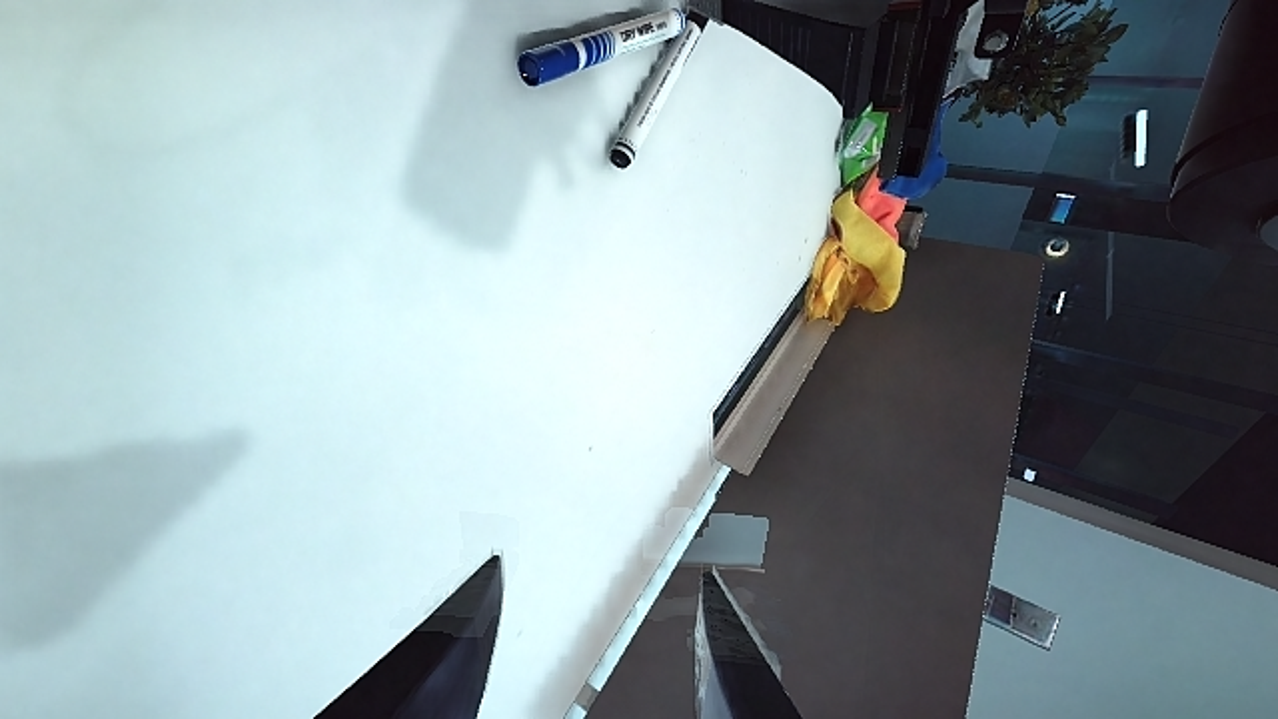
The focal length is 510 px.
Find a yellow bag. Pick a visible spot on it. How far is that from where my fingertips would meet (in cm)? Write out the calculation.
Where the fingertips would meet: at (601, 556), depth ≈ 10.1 cm
Yellow bag: at (843, 284), depth ≈ 87.6 cm
Forward = object depth − fingertip depth = 87.6 − 10.1 = 77.5 cm
Right of the fingertips ≈ 35.9 cm
Down from the fingertips ≈ -16.7 cm
Total distance = √(forward² + right² + down²) = √(77.5² + 35.9² + (-16.7)²) = 87.0 cm
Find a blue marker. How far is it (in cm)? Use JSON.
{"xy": [657, 22], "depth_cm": 30.4}
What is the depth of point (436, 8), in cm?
20.8
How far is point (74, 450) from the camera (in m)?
0.16
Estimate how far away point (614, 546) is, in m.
0.51
